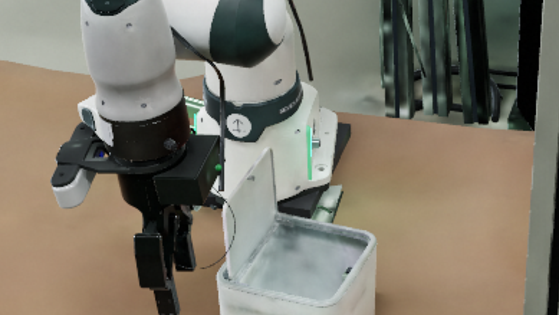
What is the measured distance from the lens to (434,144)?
2826mm

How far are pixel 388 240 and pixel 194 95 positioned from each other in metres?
0.42

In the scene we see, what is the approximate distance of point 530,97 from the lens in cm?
360.5

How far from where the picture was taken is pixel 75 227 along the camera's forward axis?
270.7 cm

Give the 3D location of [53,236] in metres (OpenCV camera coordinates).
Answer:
(-0.279, 0.098, 2.694)

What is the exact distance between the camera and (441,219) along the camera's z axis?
2.69 m

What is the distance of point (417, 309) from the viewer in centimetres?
254.2

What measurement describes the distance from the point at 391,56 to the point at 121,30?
4.761 ft

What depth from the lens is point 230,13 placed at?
212.9 centimetres

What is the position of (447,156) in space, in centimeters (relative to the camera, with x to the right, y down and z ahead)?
(21.7, -0.2, 280.3)

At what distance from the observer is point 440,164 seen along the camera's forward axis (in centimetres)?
278.8

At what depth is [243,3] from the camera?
2.13 m

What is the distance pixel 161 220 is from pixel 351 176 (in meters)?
0.62

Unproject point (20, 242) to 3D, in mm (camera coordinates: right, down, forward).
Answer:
(-319, 105, 2686)

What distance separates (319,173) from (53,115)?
41.1cm

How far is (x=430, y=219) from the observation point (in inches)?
105.92
